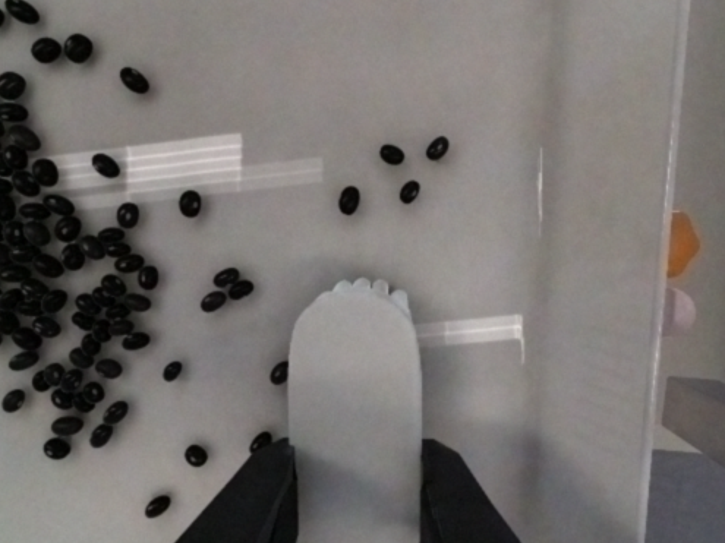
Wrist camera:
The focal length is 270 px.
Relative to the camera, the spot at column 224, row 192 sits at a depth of 9.9cm.
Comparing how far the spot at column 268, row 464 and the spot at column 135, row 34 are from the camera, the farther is the spot at column 135, row 34.
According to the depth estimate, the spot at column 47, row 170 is 10.0cm from the camera.
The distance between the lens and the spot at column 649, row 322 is 6.1cm.
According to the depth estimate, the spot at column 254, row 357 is 10.5cm from the camera.
